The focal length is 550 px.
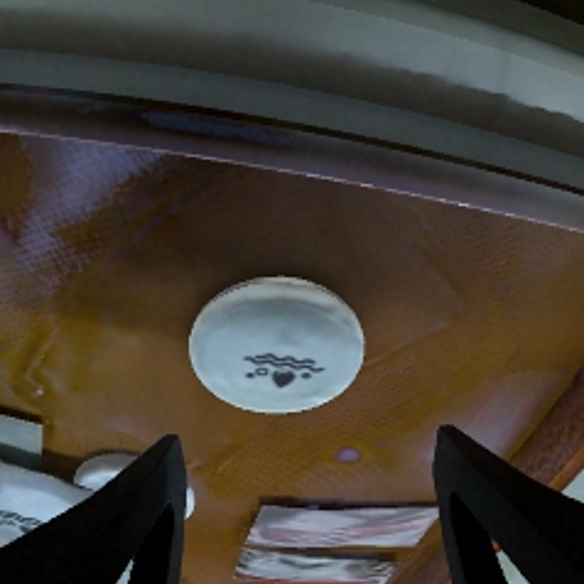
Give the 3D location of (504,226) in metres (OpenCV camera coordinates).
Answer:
(0.049, -0.015, 0.120)

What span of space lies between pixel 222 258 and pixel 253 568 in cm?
16.7

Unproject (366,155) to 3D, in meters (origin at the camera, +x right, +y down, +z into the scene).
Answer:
(0.012, -0.022, 0.086)

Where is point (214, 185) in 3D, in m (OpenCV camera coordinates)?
(-0.016, -0.022, 0.112)

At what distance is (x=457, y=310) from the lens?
13.6cm

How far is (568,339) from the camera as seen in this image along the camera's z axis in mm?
144

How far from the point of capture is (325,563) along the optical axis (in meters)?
0.22

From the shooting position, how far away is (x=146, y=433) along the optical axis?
16.5 centimetres

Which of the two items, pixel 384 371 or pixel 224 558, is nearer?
pixel 384 371

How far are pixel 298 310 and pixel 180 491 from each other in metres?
0.05

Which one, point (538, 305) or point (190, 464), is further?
point (190, 464)

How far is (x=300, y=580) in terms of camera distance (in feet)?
0.76

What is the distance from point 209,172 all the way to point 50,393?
0.09 metres

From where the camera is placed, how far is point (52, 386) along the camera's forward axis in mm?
151

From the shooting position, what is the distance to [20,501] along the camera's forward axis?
0.18 metres

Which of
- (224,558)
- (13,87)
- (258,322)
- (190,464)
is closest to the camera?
(13,87)

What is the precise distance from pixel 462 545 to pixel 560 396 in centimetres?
8.6

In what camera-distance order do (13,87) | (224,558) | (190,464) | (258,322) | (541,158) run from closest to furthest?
(13,87) → (541,158) → (258,322) → (190,464) → (224,558)

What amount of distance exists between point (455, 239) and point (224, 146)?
0.203 ft

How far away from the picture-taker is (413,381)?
0.500 ft

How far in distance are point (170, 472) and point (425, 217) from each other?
2.98 inches

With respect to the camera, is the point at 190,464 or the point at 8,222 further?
the point at 190,464

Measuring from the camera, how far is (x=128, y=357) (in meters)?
0.14
